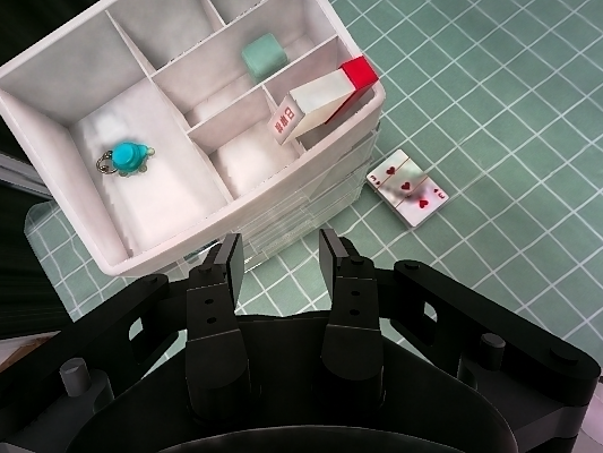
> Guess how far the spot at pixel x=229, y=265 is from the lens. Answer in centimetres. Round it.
Roughly 12 centimetres from the viewpoint.
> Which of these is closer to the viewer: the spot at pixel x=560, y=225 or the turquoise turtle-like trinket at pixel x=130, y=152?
The turquoise turtle-like trinket at pixel x=130, y=152, I think.
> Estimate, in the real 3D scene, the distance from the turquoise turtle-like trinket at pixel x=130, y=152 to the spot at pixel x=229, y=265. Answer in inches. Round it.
About 6 inches, straight-line.
